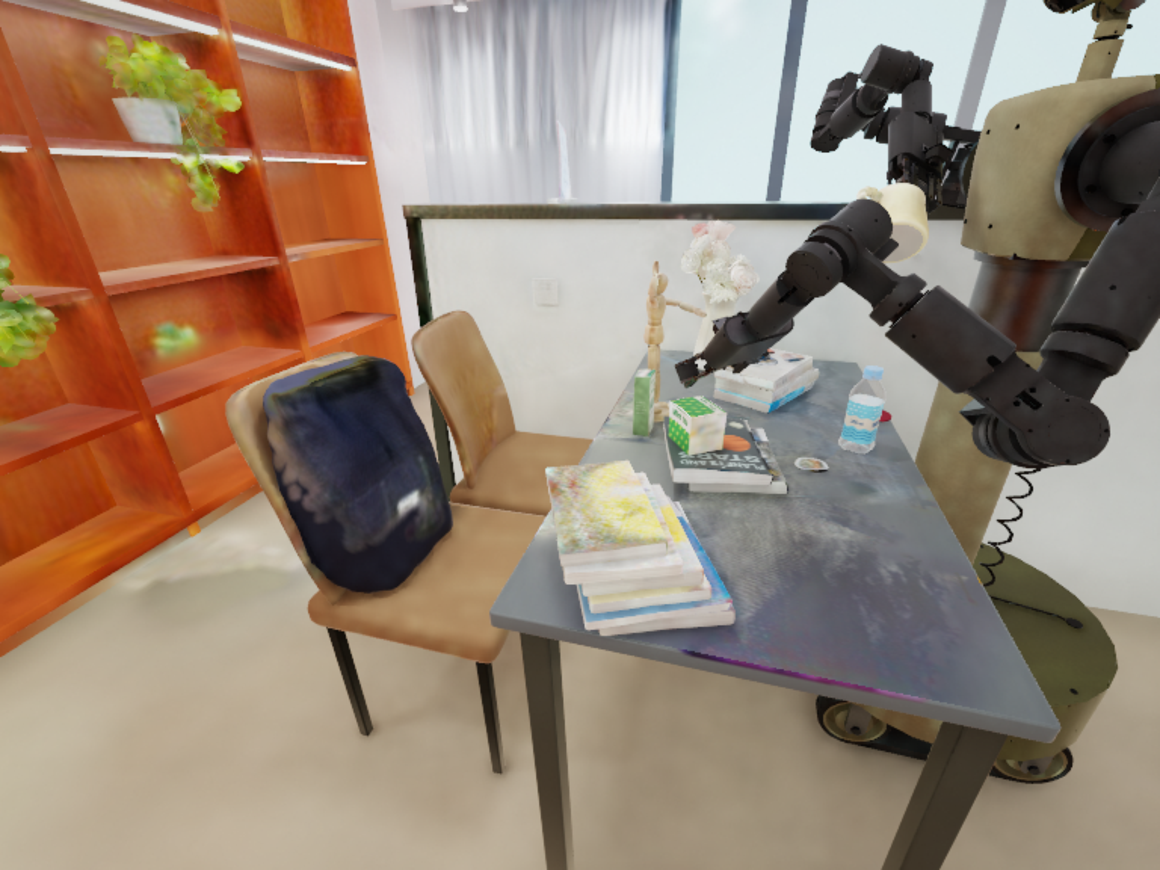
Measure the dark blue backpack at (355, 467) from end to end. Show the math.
Actual size ≈ 49.5 cm
Edge pixels: (322, 367), (395, 587)
Apparent size = √((395 − 322)² + (587 − 367)²) = 232 px
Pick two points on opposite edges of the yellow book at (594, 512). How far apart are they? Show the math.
Actual size ≈ 12.9 cm
Edge pixels: (553, 517), (652, 506)
Apparent size = √((652 − 553)² + (517 − 506)²) = 100 px
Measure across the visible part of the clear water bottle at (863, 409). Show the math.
Actual size ≈ 14.1 cm
Edge pixels: (853, 451), (871, 380)
Apparent size = √((871 − 853)² + (451 − 380)²) = 73 px
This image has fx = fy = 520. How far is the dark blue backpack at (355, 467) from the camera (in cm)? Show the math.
Distance from the camera = focal length × actual size / apparent size = 520 × 49.5 / 232 = 110.9 cm
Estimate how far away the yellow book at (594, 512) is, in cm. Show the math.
Distance from the camera = focal length × actual size / apparent size = 520 × 12.9 / 100 = 67.1 cm
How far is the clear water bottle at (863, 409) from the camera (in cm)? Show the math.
Distance from the camera = focal length × actual size / apparent size = 520 × 14.1 / 73 = 100.4 cm
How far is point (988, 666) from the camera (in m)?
0.579
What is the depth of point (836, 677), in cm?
57.0
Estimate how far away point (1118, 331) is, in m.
0.502
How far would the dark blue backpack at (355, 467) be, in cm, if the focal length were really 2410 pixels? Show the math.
Distance from the camera = focal length × actual size / apparent size = 2410 × 49.5 / 232 = 514.2 cm
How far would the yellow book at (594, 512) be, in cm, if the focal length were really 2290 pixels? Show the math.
Distance from the camera = focal length × actual size / apparent size = 2290 × 12.9 / 100 = 295.4 cm
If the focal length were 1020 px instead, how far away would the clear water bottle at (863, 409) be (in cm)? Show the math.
Distance from the camera = focal length × actual size / apparent size = 1020 × 14.1 / 73 = 197.0 cm
